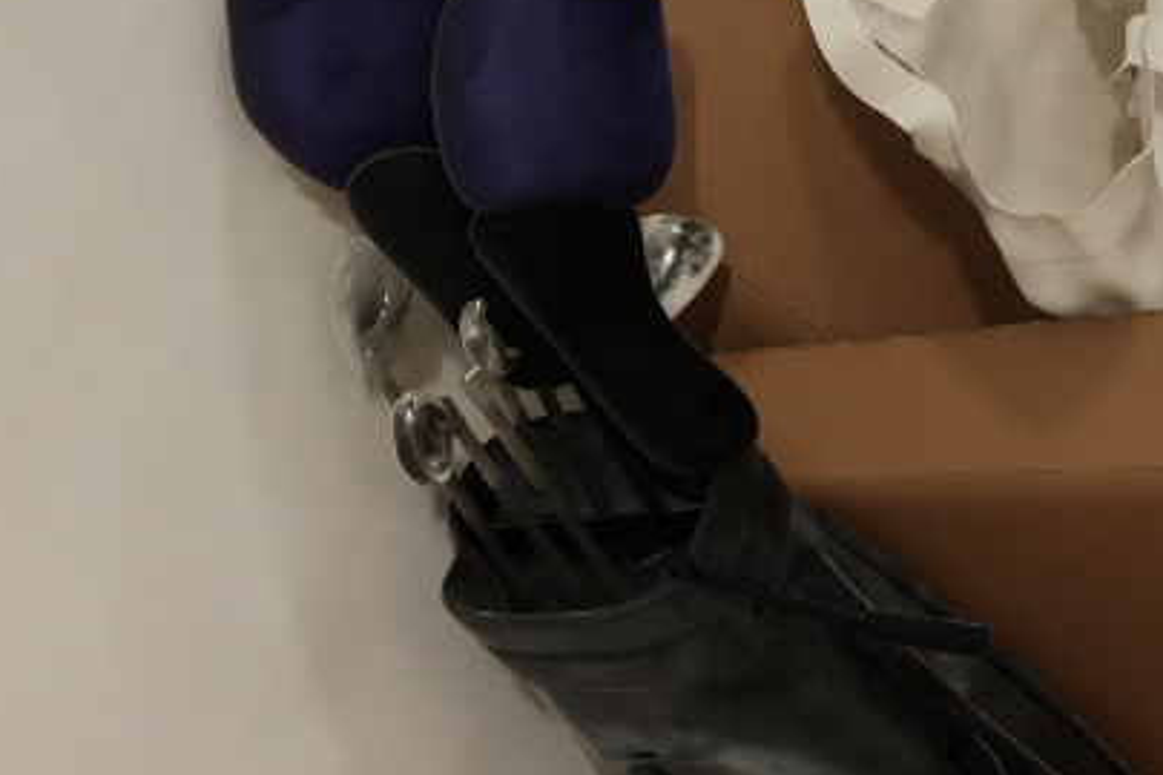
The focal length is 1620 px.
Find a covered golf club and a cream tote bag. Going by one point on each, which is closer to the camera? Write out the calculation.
Covered golf club: at (532, 84), depth ≈ 72.0 cm
Cream tote bag: at (1135, 61), depth ≈ 81.4 cm
Compare the depths: 72.0 < 81.4
Closer: covered golf club
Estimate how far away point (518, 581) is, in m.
0.93
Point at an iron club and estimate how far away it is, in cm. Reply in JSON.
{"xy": [417, 446], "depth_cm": 82.9}
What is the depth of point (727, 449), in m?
0.81
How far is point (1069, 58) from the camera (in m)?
1.11
